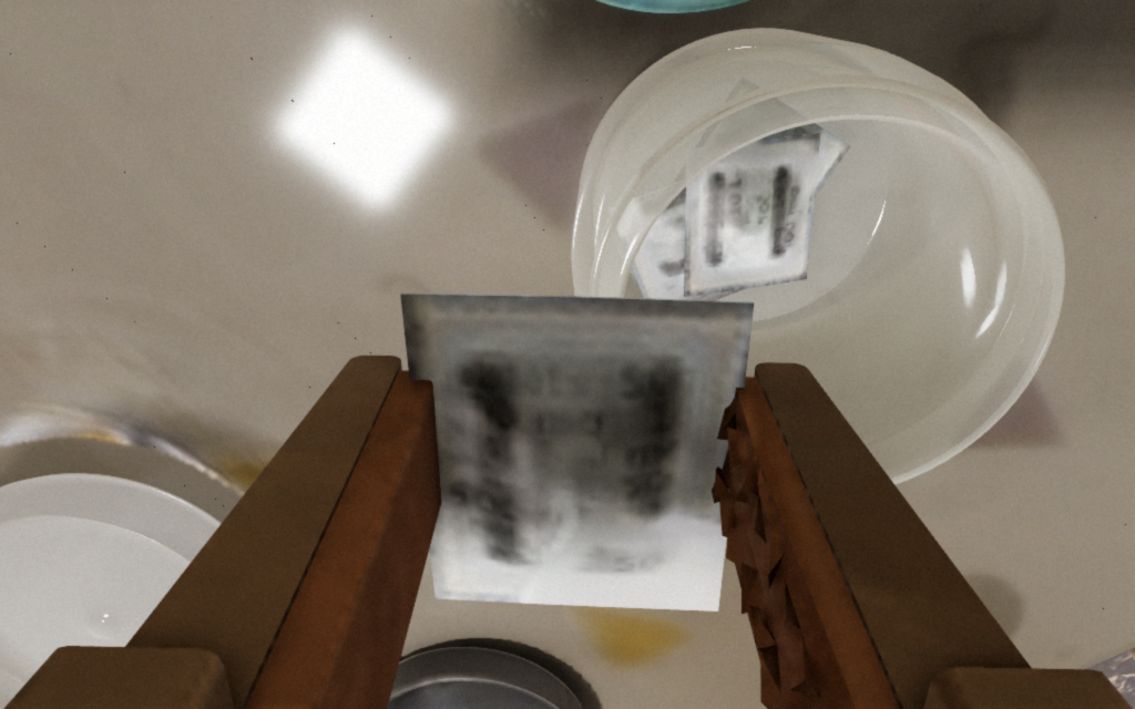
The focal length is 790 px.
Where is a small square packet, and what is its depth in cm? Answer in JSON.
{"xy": [610, 434], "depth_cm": 6.3}
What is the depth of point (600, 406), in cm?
6.2
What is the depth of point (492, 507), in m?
0.068
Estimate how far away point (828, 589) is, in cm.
4.2
